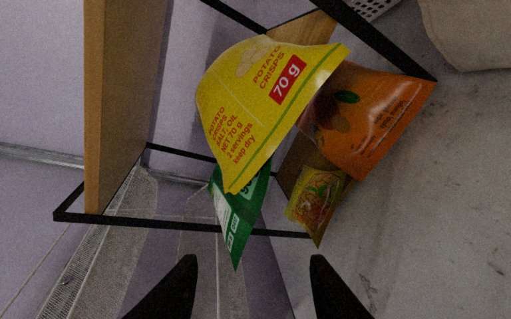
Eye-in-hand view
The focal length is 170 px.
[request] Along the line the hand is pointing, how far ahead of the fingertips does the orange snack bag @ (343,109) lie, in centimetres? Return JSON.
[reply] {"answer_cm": 18.6}
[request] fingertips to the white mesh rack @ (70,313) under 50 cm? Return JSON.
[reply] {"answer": true}
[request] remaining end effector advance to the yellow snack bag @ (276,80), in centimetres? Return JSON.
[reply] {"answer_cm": 10.8}
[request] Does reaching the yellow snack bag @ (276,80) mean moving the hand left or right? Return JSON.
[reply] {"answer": "right"}
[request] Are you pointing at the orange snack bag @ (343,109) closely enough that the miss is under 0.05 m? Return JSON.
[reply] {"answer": false}
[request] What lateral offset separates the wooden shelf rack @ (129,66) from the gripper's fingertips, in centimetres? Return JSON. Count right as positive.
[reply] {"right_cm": -13.5}
